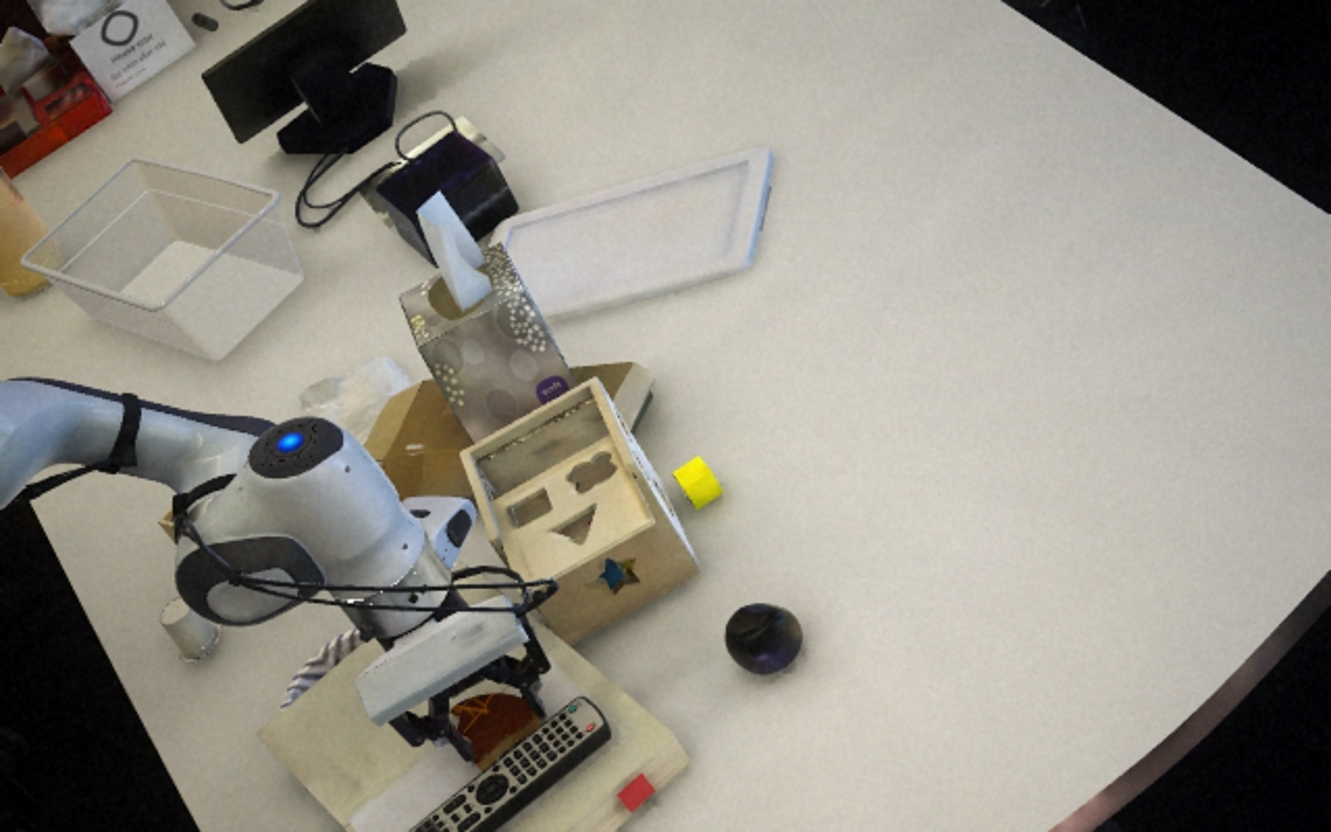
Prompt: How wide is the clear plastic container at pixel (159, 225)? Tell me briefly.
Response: The clear plastic container at pixel (159, 225): about 0.21 m.

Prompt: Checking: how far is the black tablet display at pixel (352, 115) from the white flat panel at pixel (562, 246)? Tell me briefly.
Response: Somewhere around 0.53 m.

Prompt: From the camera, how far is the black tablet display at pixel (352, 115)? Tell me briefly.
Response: I'd estimate 3.00 m.

